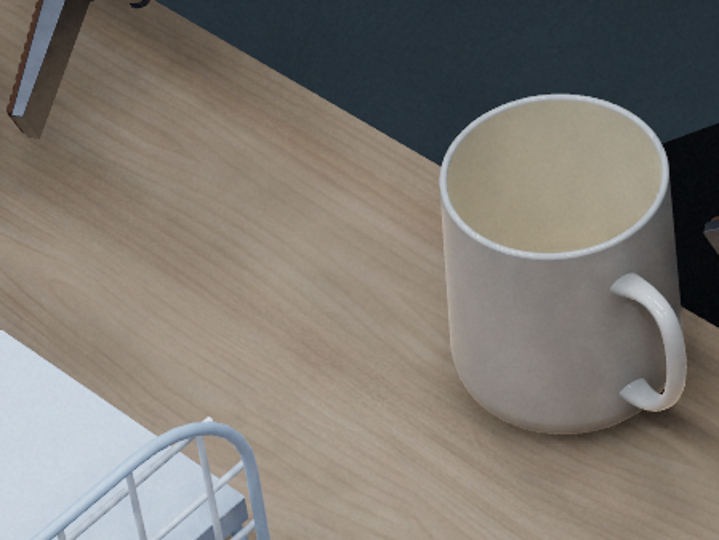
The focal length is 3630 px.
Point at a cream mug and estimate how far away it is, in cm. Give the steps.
Location: (534, 177)
Opposite edges: (545, 94), (575, 434)
Size in the image = sqrt((575 - 545)^2 + (434 - 94)^2) = 341 px
True size ≈ 11.8 cm
Depth = focal length * true size / size in the image = 3630 * 11.8 / 341 = 125.6 cm
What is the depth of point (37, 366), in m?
1.03
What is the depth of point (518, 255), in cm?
120.2
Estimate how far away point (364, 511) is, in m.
1.25
